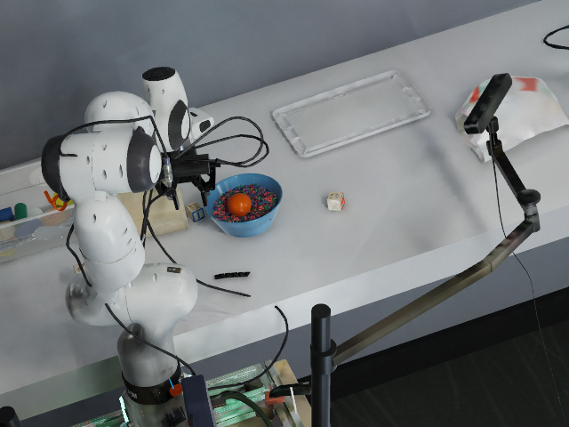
[request] How much is the distance from the blue bowl near <238, 229> to the spot at pixel <491, 212>? [metres] Answer in a sentence.
[reply] A string stretched from the blue bowl near <238, 229> to the spot at pixel <491, 212> would measure 0.5 m.
[request] Does the orange ball near <241, 208> sit beyond the 2.8 m mark from the camera? (yes/no)
[reply] Yes.
[request] Compute the depth of the blue bowl near <238, 229> in camera coordinates. [metres] Use a full sentence.
[reply] The camera's distance to the blue bowl near <238, 229> comes out to 4.0 m.
[request] depth of the letter block near <196, 208>
[metres] Answer in a sentence.
[reply] The estimated depth of the letter block near <196, 208> from the camera is 4.1 m.
[request] Depth to the spot at pixel <419, 338>, please. [metres] Answer in a sentence.
[reply] The z-distance from the camera to the spot at pixel <419, 338> is 5.1 m.
[request] Quick one: the spot at pixel <227, 219> nearer the lens than the spot at pixel <98, 240>? (yes/no)
[reply] No.
[request] If you measured straight from the spot at pixel <508, 34> to the letter block near <196, 208> with a ruler, what would you get? [metres] Answer in a sentence.
[reply] Taking depth into account, the spot at pixel <508, 34> and the letter block near <196, 208> are 0.9 m apart.
